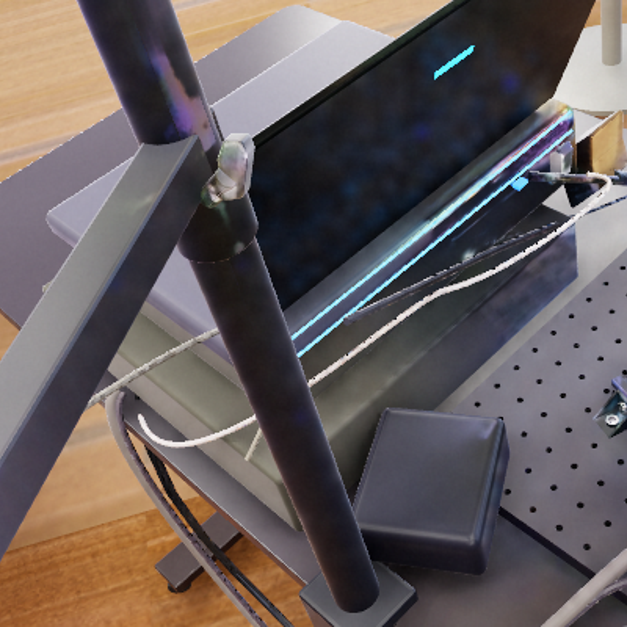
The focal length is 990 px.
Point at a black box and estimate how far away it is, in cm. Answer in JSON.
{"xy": [414, 463], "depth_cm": 74.0}
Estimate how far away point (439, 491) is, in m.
0.719
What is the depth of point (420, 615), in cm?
72.2
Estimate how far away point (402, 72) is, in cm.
58.3
